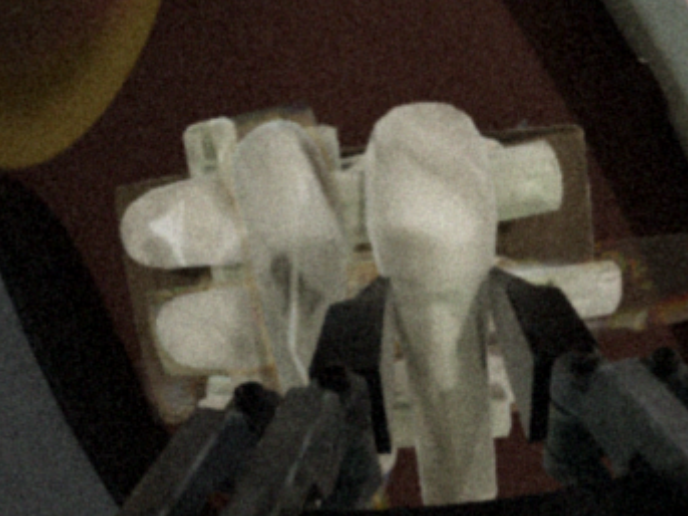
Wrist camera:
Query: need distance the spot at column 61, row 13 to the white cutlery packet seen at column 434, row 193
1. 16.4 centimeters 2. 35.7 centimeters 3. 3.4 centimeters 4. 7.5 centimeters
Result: 2
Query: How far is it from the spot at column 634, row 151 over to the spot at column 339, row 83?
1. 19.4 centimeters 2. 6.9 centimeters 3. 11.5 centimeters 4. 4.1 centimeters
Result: 1
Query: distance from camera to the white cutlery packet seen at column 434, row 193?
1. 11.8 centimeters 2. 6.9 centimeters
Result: 1
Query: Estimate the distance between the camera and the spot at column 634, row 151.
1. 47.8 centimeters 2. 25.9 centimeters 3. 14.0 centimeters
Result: 2
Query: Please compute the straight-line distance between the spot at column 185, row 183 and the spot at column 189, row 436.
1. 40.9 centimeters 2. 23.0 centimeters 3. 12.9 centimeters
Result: 3
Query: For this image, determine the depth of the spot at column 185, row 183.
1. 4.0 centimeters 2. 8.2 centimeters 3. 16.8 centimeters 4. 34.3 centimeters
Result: 3
